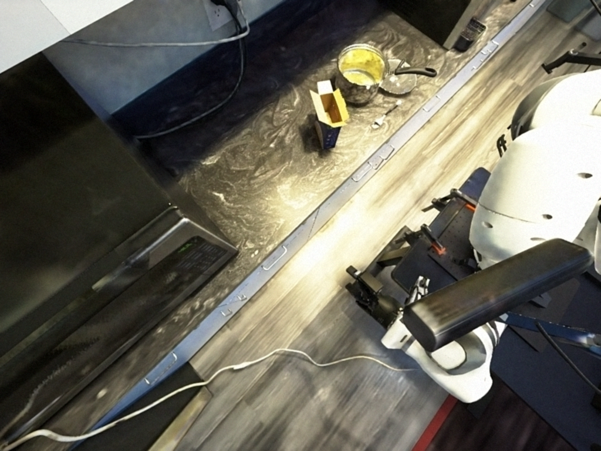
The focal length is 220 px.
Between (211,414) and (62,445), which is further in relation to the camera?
(211,414)

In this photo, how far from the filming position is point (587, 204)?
0.254 m

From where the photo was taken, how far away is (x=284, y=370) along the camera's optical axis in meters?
1.355

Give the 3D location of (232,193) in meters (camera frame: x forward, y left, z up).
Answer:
(0.709, 0.219, 0.103)

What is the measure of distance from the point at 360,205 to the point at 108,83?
1449 millimetres

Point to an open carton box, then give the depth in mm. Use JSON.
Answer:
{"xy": [327, 107], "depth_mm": 724}

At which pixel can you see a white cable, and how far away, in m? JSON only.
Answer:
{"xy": [155, 44], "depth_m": 0.517}

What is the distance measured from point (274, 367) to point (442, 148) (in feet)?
6.701

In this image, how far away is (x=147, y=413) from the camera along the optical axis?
2.892 ft

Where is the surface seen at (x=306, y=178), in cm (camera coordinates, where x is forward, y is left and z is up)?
(73.2, -1.8, 15.4)

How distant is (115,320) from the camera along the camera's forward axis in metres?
0.403

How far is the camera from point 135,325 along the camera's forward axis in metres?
0.491

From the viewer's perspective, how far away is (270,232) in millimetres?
681

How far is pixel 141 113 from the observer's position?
69.3cm

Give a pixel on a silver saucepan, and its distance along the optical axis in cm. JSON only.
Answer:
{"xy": [355, 95], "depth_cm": 76.5}

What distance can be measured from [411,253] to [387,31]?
915mm

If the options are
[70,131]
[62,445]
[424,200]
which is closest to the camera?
[70,131]

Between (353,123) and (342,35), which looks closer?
(353,123)

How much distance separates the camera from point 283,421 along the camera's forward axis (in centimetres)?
128.8

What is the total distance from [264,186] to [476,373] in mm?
667
